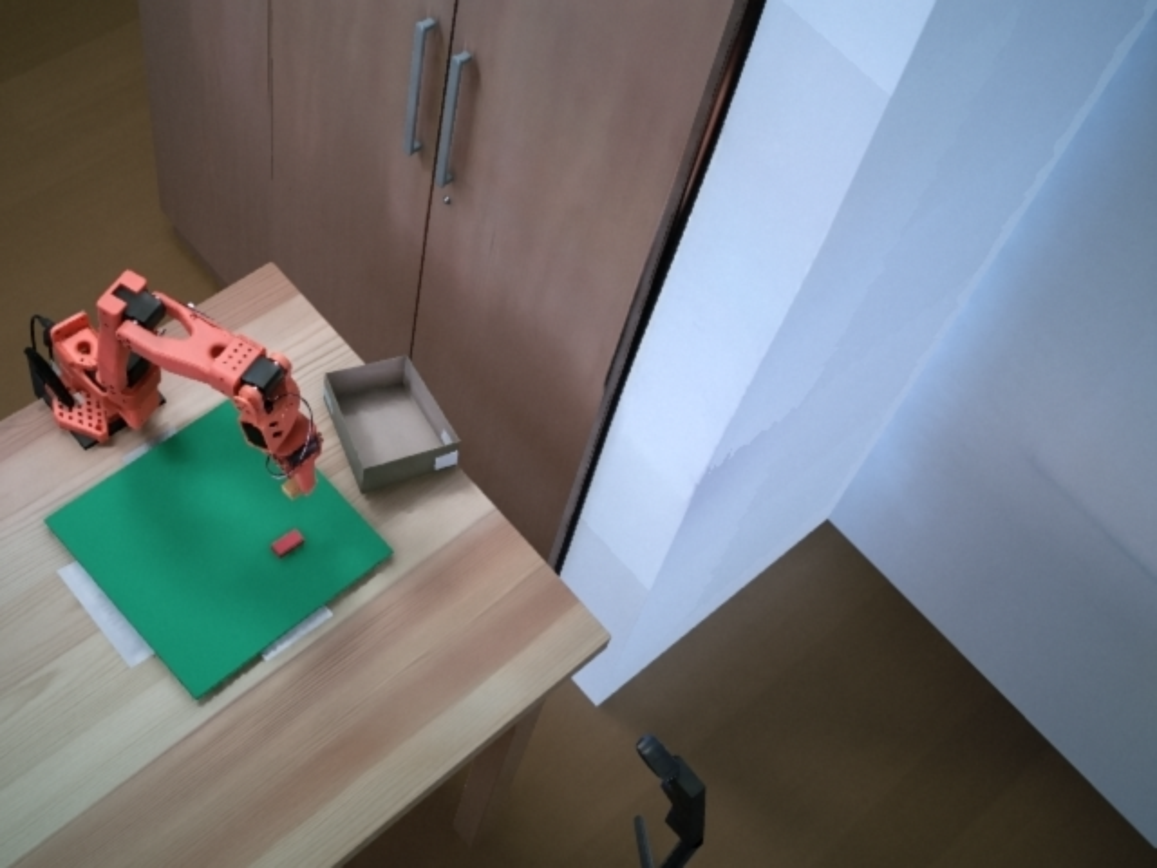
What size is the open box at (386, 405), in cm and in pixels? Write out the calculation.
Actual size ~ 13.5 cm
Edges: (372, 363), (411, 479)
Size in the image = sqrt((411 - 372)**2 + (479 - 363)**2) = 122 px
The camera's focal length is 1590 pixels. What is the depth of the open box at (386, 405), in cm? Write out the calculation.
Depth = focal length * actual size / size in the image = 1590 * 13.5 / 122 = 175.9 cm
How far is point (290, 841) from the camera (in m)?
1.517
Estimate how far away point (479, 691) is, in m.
1.623
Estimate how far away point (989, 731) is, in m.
2.510
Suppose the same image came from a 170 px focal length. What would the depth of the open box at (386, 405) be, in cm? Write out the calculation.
Depth = focal length * actual size / size in the image = 170 * 13.5 / 122 = 18.8 cm
